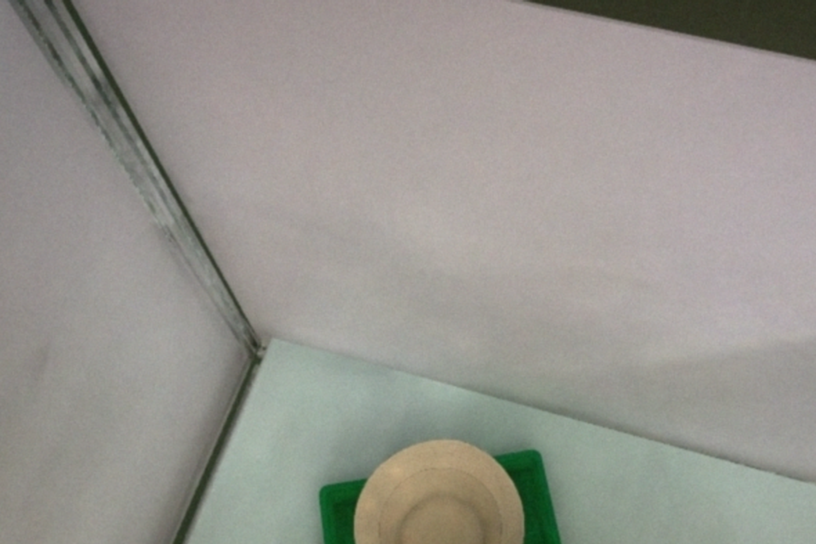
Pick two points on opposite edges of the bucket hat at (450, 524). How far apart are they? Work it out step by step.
Physical size ≈ 24.6 cm
Opposite edges: (354, 524), (524, 524)
Apparent size = 524 - 354 = 170 px
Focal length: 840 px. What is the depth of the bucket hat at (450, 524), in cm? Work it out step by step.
Distance = focal length × physical size / apparent size = 840 × 24.6 / 170 = 121.6 cm
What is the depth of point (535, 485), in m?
1.435
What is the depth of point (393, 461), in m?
1.257
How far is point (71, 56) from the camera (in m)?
0.814
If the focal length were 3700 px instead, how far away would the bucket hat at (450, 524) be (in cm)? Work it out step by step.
Distance = focal length × physical size / apparent size = 3700 × 24.6 / 170 = 535.4 cm
